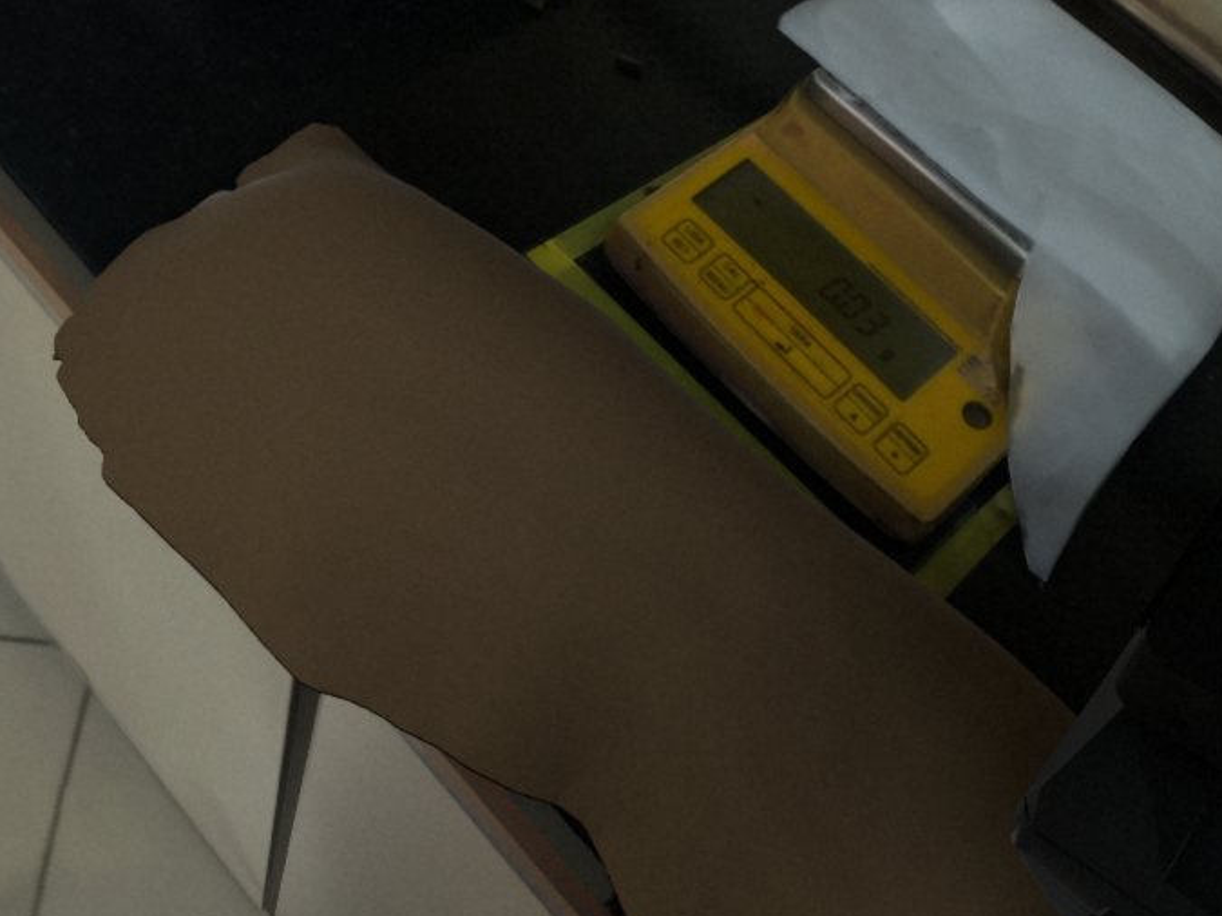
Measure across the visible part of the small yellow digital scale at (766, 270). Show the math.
Physical span ≈ 15.9 cm
Opposite edges: (709, 155), (1006, 440)
Apparent span = √((1006 - 709)² + (440 - 155)²) = 412 px
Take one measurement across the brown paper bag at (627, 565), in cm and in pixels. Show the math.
Physical span ≈ 13.0 cm
Opposite edges: (461, 764), (736, 436)
Apparent span = √((736 - 461)² + (764 - 436)²) = 428 px
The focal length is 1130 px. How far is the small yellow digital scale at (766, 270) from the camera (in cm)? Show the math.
Depth = focal length × physical span / apparent span = 1130 × 15.9 / 412 = 43.6 cm
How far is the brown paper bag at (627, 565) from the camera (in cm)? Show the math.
Depth = focal length × physical span / apparent span = 1130 × 13.0 / 428 = 34.3 cm
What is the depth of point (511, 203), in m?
0.465
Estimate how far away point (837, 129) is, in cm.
44.4
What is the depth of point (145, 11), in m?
0.470
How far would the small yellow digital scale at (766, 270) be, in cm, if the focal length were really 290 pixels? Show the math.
Depth = focal length × physical span / apparent span = 290 × 15.9 / 412 = 11.2 cm
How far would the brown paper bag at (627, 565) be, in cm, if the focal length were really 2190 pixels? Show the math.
Depth = focal length × physical span / apparent span = 2190 × 13.0 / 428 = 66.5 cm
